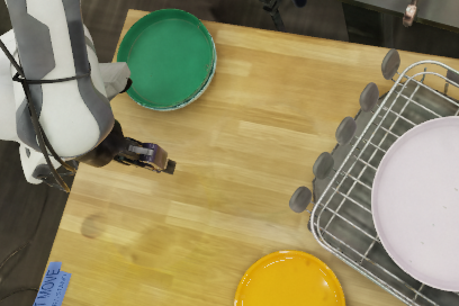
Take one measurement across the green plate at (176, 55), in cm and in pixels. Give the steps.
True size: about 17.8 cm
Edges: (152, 12), (179, 103)
Apparent size = sqrt((179 - 152)^2 + (103 - 12)^2) = 95 px
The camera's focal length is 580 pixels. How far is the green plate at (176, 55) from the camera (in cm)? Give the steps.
Depth = focal length * true size / apparent size = 580 * 17.8 / 95 = 108.7 cm
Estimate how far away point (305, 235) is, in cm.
93.8
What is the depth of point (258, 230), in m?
0.96
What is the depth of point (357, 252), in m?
0.86
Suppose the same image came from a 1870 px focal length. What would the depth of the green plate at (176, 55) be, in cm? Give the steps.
Depth = focal length * true size / apparent size = 1870 * 17.8 / 95 = 350.4 cm
